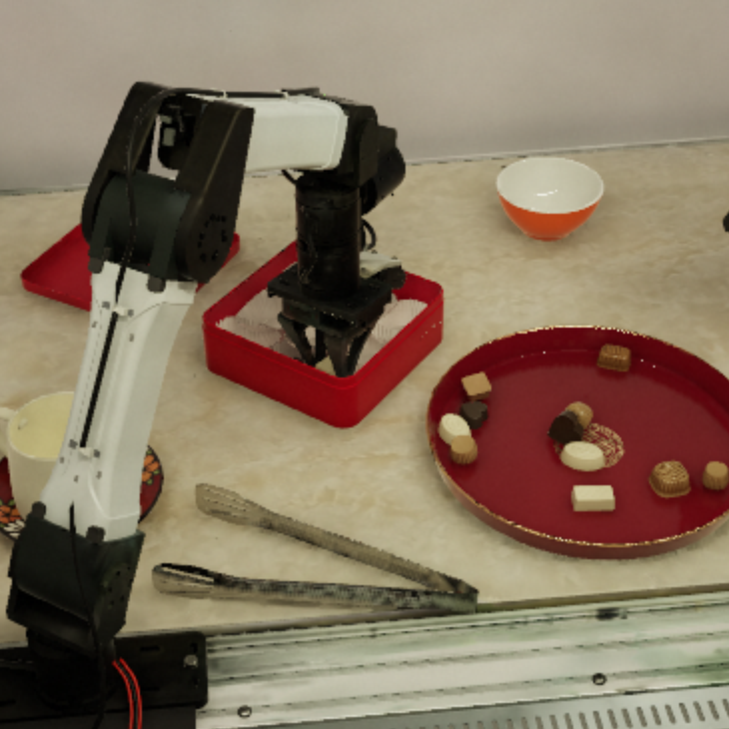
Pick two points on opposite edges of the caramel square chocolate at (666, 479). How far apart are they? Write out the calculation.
Actual span: about 3.4 cm
Opposite edges: (649, 479), (688, 479)
Span in the image = 688 - 649 = 39 px
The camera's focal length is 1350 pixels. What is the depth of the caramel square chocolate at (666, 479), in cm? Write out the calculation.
Distance from the camera = focal length * actual span / span in the image = 1350 * 3.4 / 39 = 117.7 cm
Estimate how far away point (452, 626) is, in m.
1.094
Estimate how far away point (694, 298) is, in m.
1.420
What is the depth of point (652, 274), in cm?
145.6
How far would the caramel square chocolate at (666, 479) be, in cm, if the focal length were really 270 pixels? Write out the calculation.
Distance from the camera = focal length * actual span / span in the image = 270 * 3.4 / 39 = 23.5 cm
